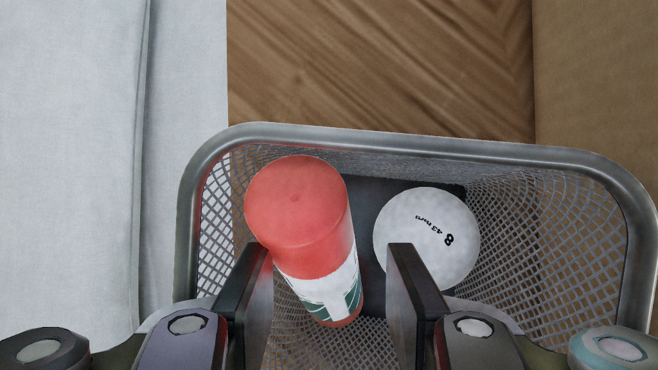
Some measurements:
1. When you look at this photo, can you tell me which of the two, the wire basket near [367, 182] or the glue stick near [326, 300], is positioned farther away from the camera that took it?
The wire basket
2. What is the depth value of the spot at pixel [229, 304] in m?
Approx. 0.074 m
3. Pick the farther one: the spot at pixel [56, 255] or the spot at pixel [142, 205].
The spot at pixel [142, 205]
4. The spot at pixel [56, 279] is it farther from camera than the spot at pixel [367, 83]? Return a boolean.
True
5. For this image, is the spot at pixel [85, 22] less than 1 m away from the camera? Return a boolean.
True
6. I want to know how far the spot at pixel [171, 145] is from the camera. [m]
Approx. 0.561 m
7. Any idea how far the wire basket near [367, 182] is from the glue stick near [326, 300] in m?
Approx. 0.070 m
